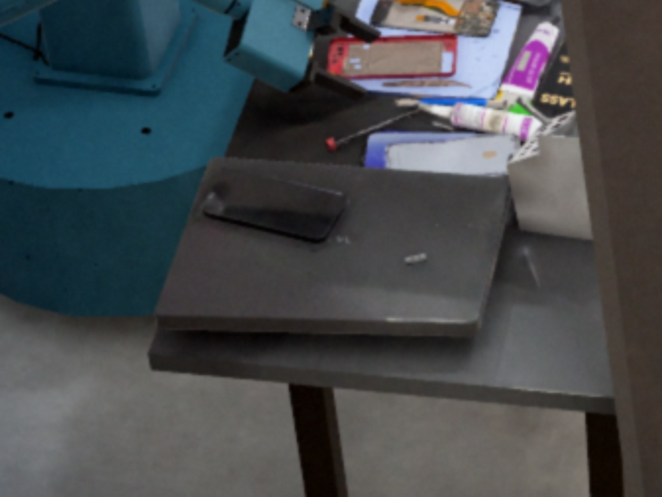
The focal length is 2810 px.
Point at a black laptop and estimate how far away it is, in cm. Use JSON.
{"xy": [226, 256], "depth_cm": 300.3}
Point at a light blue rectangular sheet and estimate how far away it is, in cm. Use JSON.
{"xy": [480, 73], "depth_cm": 328.5}
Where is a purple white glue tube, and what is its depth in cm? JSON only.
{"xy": [525, 75], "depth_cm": 327.6}
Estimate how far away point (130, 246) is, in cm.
358.3
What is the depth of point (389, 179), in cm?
308.6
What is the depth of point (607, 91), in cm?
250.8
